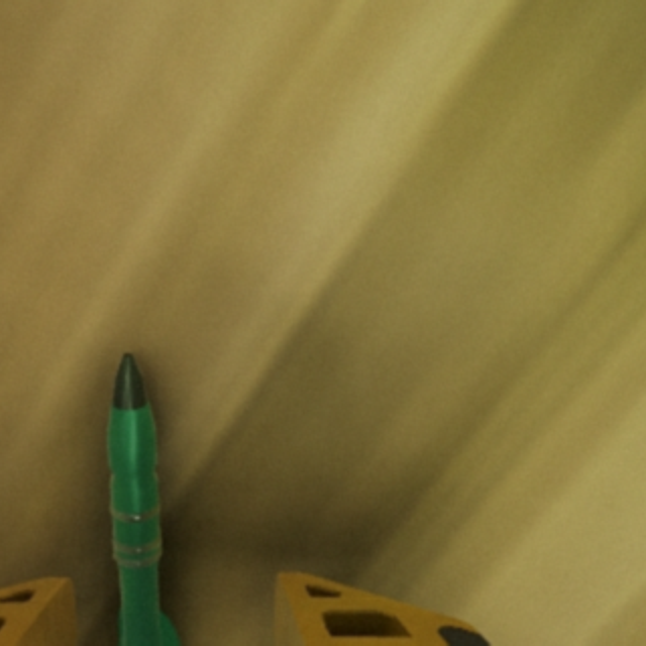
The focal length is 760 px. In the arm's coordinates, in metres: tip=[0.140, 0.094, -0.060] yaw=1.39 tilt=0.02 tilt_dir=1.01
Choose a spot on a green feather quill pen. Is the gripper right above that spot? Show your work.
Green feather quill pen: at (148, 622)
Spot straight below the gripper: (180, 560)
Offset right in the picture ≈ -0.006 m
Offset up in the picture ≈ -0.009 m
Picture right, in the arm's axes = (cos(yaw), sin(yaw)) = (cos(1.39), sin(1.39)) = (0.180, 0.984)
Picture up, in the arm's axes = (-sin(yaw), cos(yaw)) = (-0.984, 0.180)
Move = offset right × picture right + offset up × picture up = -0.006 × (0.180, 0.984) + (-0.009) × (-0.984, 0.180) = (0.008, -0.008) m
Goal = tip + move = (0.140, 0.094) + (0.008, -0.008) = (0.148, 0.086) m
Distance to move = √(0.008² + (-0.008)²) = 0.011 m
Lined up (within 0.02 m)? 0.011 < 0.02, so yes
